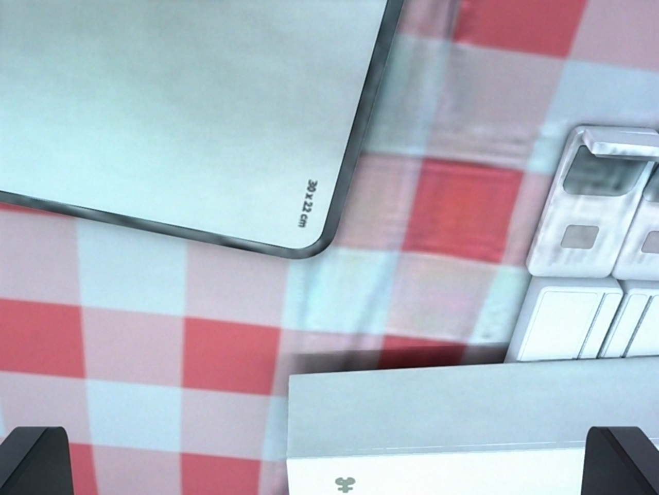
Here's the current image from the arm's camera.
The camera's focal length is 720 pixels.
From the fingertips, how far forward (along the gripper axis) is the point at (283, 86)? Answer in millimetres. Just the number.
129
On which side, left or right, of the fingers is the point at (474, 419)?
right
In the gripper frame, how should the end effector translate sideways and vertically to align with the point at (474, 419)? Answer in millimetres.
54 right; 62 down
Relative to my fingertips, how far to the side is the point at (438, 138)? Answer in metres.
0.038 right
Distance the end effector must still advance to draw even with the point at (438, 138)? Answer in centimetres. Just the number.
13.9
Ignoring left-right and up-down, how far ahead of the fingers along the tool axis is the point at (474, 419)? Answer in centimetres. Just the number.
12.8
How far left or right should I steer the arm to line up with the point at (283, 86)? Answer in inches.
0.6 left
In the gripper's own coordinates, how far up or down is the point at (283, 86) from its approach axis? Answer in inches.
2.3 up
